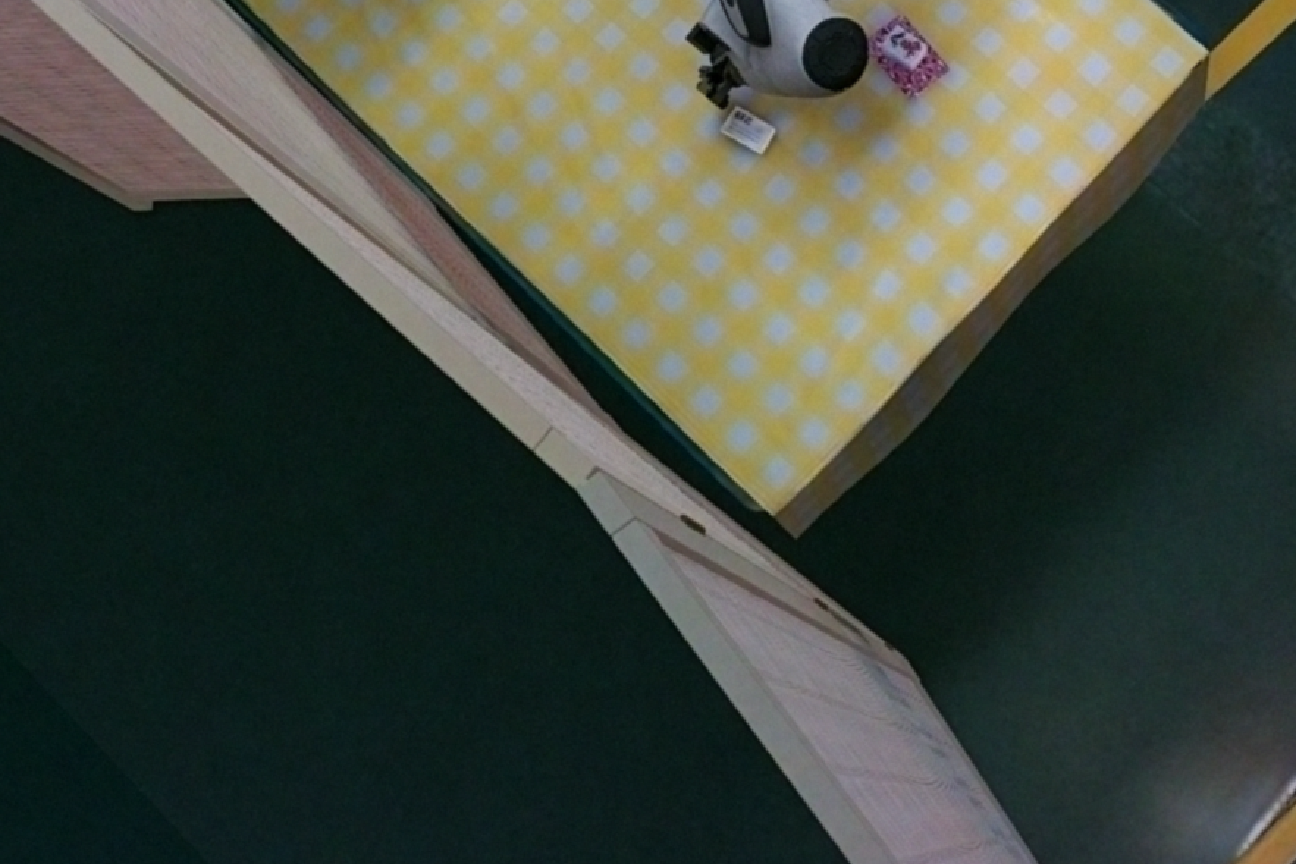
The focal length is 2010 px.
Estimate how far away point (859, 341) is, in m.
2.119
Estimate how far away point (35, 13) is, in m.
2.324
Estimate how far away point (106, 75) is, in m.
2.521
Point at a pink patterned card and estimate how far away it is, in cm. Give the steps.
Pixel: (913, 81)
Edge pixels: (881, 27), (930, 86)
Apparent span = √((930 − 881)² + (86 − 27)²) = 77 px
Physical span ≈ 8.8 cm
Distance = focal length × physical span ÷ apparent span = 2010 × 8.8 ÷ 77 = 229.7 cm
